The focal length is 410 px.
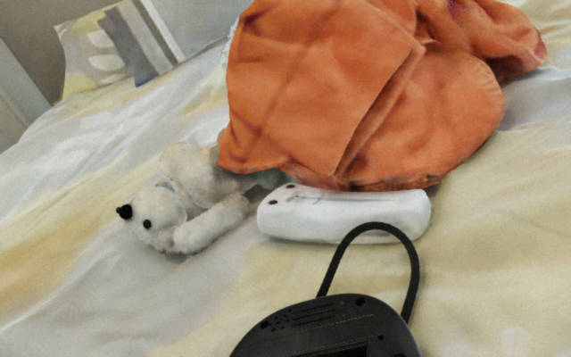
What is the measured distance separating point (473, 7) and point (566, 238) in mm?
275

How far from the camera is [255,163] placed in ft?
1.219

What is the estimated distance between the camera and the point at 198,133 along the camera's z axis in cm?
64.4

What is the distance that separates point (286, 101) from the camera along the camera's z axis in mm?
355

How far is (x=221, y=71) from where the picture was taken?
38.56 inches

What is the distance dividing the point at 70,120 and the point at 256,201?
1012 millimetres

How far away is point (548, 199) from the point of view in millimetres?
226

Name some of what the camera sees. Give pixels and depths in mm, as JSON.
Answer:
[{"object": "cream plush bear", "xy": [213, 191], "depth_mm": 386}, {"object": "black cable", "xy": [413, 274], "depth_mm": 241}]

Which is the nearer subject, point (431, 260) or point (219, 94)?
point (431, 260)

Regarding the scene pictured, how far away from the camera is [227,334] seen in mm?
262

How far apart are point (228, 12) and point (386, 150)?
108.4 centimetres

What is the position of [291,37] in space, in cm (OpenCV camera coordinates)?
(0.5, -12.6, 36.4)

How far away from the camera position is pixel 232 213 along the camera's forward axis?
36.7 cm

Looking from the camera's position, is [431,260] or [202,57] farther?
[202,57]

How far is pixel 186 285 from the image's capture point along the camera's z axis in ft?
1.090

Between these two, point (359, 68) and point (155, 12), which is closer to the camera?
point (359, 68)

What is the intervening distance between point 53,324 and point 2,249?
10.41 inches

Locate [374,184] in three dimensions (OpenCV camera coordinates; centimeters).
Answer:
(7.1, 0.5, 32.3)
